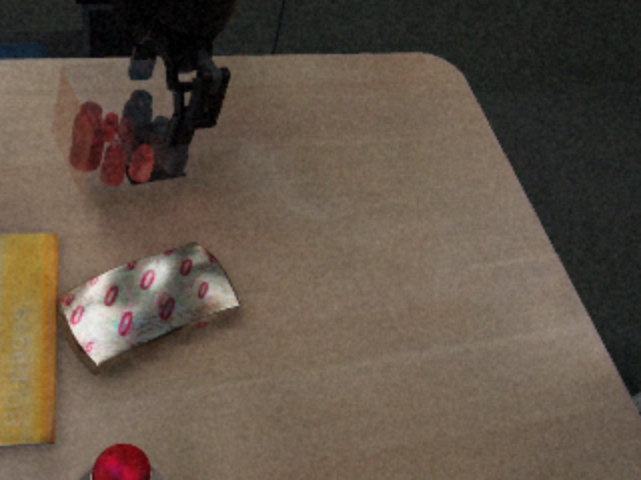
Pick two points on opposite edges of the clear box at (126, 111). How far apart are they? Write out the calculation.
True size: about 11.3 cm
Opposite edges: (118, 62), (139, 185)
Size in pixels = sqrt((139 - 118)^2 + (185 - 62)^2) = 125 px
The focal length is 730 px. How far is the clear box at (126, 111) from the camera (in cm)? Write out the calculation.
Distance from the camera = focal length * true size / size in pixels = 730 * 11.3 / 125 = 66.0 cm
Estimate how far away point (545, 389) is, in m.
0.746
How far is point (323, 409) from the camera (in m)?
0.678
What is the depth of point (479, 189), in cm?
88.5
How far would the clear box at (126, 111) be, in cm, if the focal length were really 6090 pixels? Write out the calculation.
Distance from the camera = focal length * true size / size in pixels = 6090 * 11.3 / 125 = 550.5 cm
